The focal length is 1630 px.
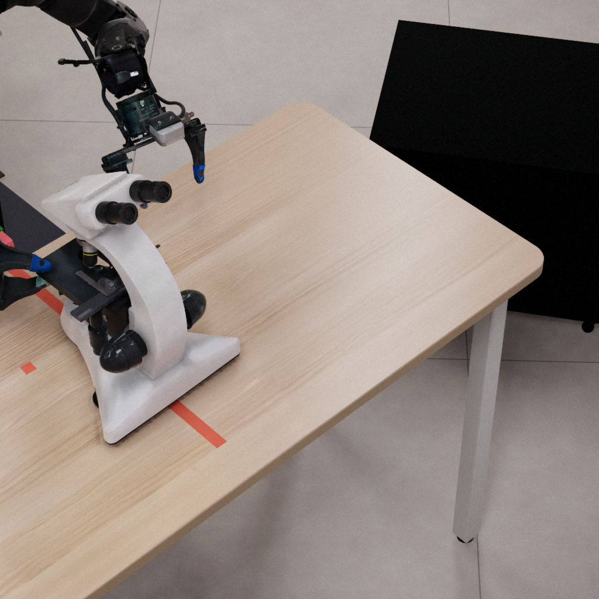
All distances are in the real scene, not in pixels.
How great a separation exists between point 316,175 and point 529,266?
1.365ft

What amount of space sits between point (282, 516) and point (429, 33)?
1147 mm

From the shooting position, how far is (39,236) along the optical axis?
3.056 metres

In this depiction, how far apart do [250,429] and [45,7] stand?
0.725m

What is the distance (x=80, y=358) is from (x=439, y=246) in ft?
2.057

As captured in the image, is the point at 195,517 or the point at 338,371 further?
the point at 338,371

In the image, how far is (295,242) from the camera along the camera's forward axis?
2.715 metres

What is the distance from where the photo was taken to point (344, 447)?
337.5 centimetres

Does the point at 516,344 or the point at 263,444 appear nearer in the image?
the point at 263,444

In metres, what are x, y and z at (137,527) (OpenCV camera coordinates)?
(-0.229, 0.321, 2.294)

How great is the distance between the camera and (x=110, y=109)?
2.444 m

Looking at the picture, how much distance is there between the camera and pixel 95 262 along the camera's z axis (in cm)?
235.6

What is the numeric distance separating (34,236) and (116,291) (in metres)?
0.736

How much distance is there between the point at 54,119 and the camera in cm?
415.2

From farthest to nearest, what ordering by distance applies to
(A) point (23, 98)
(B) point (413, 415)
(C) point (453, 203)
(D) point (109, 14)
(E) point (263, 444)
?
1. (A) point (23, 98)
2. (B) point (413, 415)
3. (C) point (453, 203)
4. (D) point (109, 14)
5. (E) point (263, 444)

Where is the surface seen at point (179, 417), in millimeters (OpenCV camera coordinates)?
(-179, 177, 2440)

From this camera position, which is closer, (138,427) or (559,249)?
(138,427)

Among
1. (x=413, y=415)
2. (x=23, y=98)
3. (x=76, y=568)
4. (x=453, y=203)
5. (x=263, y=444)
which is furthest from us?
(x=23, y=98)

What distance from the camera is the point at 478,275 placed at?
265.8 cm

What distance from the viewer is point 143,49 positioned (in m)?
2.562

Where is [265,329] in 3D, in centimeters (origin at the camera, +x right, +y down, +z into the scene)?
(-5.4, 4.8, 257.1)

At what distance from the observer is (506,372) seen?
3524 millimetres

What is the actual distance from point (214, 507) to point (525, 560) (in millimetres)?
1029
